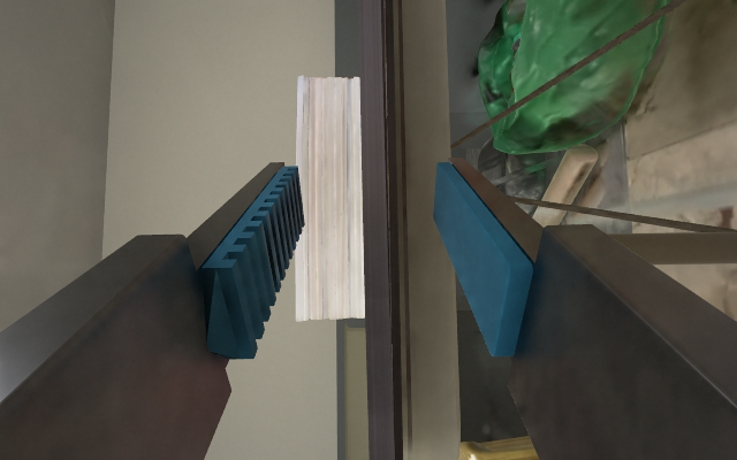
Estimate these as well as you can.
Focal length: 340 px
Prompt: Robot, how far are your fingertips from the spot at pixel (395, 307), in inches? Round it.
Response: roughly 2 in

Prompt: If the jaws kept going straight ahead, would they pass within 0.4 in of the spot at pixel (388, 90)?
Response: nope

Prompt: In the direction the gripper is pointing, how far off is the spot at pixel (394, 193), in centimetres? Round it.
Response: roughly 4 cm

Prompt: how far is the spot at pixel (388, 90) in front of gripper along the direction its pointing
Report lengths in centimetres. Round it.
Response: roughly 6 cm

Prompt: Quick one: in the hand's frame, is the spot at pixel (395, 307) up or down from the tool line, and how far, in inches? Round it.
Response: down by 2 in

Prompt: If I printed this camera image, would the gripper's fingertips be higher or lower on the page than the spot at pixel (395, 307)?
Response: higher

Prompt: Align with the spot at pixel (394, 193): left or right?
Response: right

